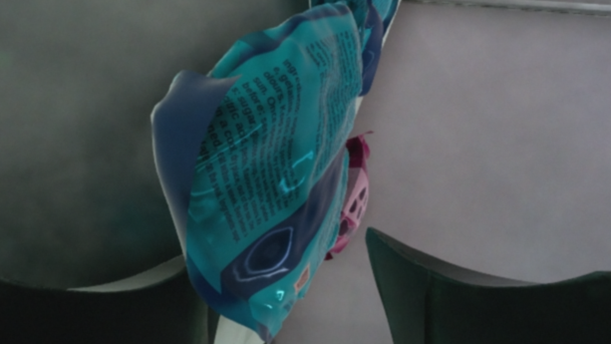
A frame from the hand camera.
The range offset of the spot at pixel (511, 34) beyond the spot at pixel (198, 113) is 37 cm.
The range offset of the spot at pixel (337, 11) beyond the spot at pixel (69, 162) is 3 cm.
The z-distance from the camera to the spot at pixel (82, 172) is 6 cm.
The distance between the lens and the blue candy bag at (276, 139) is 7 cm.
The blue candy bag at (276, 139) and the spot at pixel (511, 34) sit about 56 cm from each other.
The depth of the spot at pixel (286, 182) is 9 cm.
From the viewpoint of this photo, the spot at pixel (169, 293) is 8 cm away.
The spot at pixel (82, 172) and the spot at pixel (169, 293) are 5 cm apart.
